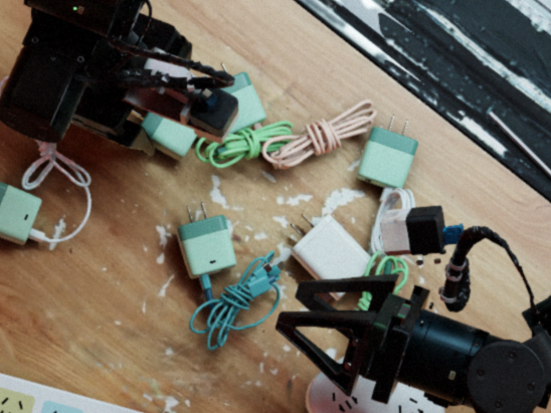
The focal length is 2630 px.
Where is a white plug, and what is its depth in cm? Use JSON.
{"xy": [339, 249], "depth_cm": 222.1}
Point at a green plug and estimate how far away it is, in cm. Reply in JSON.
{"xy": [202, 251], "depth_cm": 221.6}
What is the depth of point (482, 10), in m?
2.30
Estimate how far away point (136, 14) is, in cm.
202.9
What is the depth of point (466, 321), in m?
2.24
